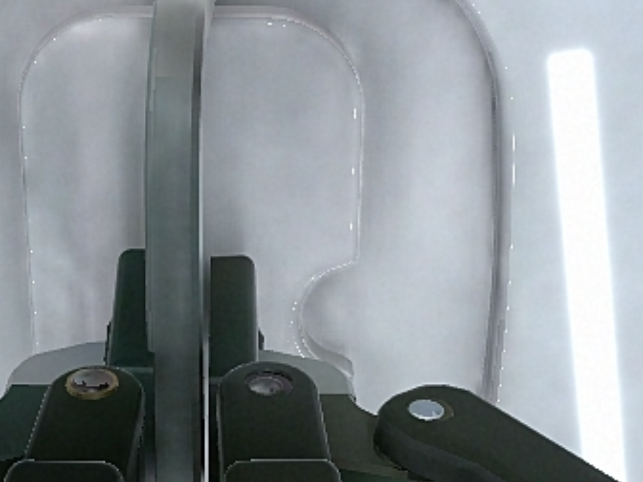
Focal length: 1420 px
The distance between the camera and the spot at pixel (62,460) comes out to 16 centimetres.
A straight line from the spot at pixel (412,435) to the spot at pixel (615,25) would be 7 centimetres long.
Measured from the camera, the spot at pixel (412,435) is 16 centimetres away.
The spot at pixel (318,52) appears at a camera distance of 20 centimetres.
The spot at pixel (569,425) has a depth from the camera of 23 centimetres.
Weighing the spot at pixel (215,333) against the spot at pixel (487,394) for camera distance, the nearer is the spot at pixel (215,333).
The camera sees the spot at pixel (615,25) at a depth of 20 centimetres.
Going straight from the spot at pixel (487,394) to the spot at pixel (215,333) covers 6 centimetres.
